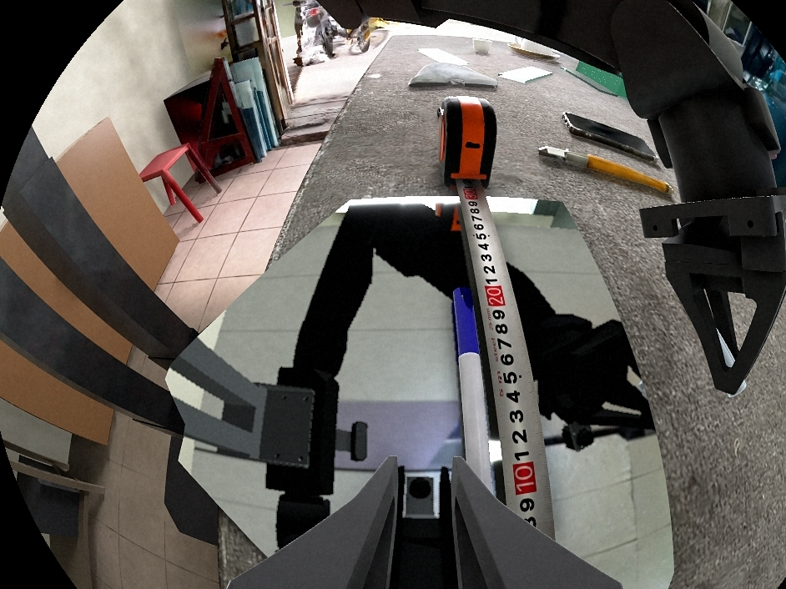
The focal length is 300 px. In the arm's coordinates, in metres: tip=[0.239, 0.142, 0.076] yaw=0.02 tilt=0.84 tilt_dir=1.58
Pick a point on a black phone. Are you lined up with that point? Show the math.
Black phone: pixel (613, 141)
Where the gripper would land if lowered straight down: (423, 471)
Offset right in the picture ≈ 0.251 m
Offset up in the picture ≈ 0.363 m
Picture right, in the arm's axes = (cos(yaw), sin(yaw)) = (cos(0.02), sin(0.02)) = (1.000, 0.020)
Picture up, in the arm's axes = (-sin(yaw), cos(yaw)) = (-0.020, 1.000)
Move = offset right × picture right + offset up × picture up = 0.251 × (1.000, 0.020) + 0.363 × (-0.020, 1.000) = (0.244, 0.368) m
Target = tip + move = (0.239, 0.142) + (0.244, 0.368) = (0.483, 0.510) m
Distance to move = √(0.244² + 0.368²) = 0.442 m
Lined up (within 0.02 m)? 0.442 ≥ 0.02, so no
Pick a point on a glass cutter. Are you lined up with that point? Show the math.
Glass cutter: pixel (639, 177)
Where the gripper would land if lowered straight down: (423, 471)
Offset right in the picture ≈ 0.240 m
Offset up in the picture ≈ 0.268 m
Picture right, in the arm's axes = (cos(yaw), sin(yaw)) = (cos(0.02), sin(0.02)) = (1.000, 0.020)
Picture up, in the arm's axes = (-sin(yaw), cos(yaw)) = (-0.020, 1.000)
Move = offset right × picture right + offset up × picture up = 0.240 × (1.000, 0.020) + 0.268 × (-0.020, 1.000) = (0.235, 0.273) m
Target = tip + move = (0.239, 0.142) + (0.235, 0.273) = (0.474, 0.415) m
Distance to move = √(0.235² + 0.273²) = 0.360 m
Lined up (within 0.02 m)? 0.360 ≥ 0.02, so no
